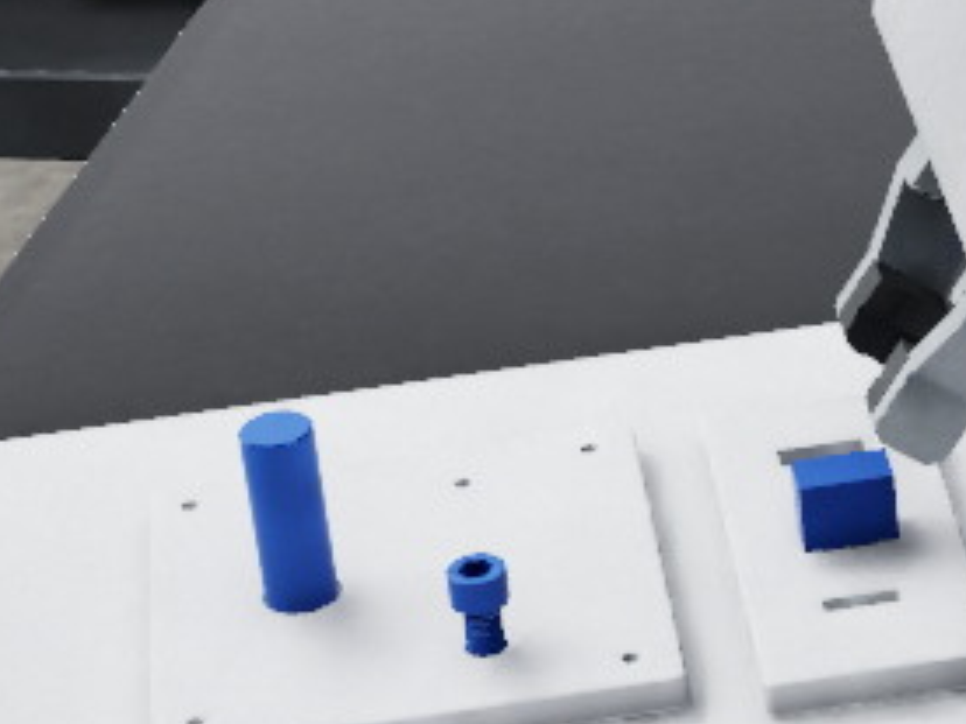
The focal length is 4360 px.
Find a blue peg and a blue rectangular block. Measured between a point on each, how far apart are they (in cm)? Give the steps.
Blue peg: pixel (292, 508), depth ~ 92.5 cm
Blue rectangular block: pixel (838, 494), depth ~ 93.6 cm
Offset in the image plane ~ 11.6 cm
Depth offset = 93.6 - 92.5 = 1.1 cm
Straight-line distance = sqrt(offset in the image plane**2 + depth offset**2) = sqrt(11.6**2 + 1.1**2) = 11.7 cm
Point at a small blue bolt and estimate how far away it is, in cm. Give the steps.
Position in the image: (484, 578)
Opposite edges: (473, 553), (488, 656)
Size in pixels = sqrt((488 - 473)**2 + (656 - 553)**2) = 104 px
Physical size ~ 2.2 cm
Depth = focal length * physical size / size in pixels = 4360 * 2.2 / 104 = 92.2 cm
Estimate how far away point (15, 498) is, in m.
1.005
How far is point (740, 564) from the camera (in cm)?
93.9
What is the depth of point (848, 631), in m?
0.912
